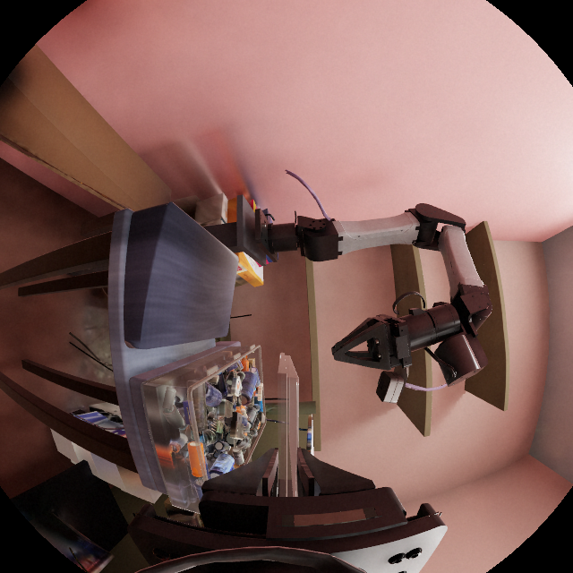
Please compare the spot at pixel [266, 245] and the greyish-beige carton at [215, 212] and say which is nearer to the camera.
1. the spot at pixel [266, 245]
2. the greyish-beige carton at [215, 212]
Answer: 1. the spot at pixel [266, 245]
The spot at pixel [235, 431]: more than 9 cm from the lens or not?
1. Yes
2. No
Answer: 1. Yes
How far back from the spot at pixel [367, 484] is the spot at pixel [119, 480] along the optical axis?
1. 57.2 cm
2. 27.6 cm
3. 39.7 cm
Answer: 2. 27.6 cm
Can you estimate how far the greyish-beige carton at [215, 212] is from the spot at pixel [411, 216]?
1. 10.8 cm
2. 18.3 cm
3. 31.0 cm
4. 52.6 cm
Answer: 4. 52.6 cm
distance camera the spot at pixel [307, 241]
1. 18.6 cm
2. 11.6 cm
3. 29.6 cm
4. 47.3 cm
Answer: 4. 47.3 cm
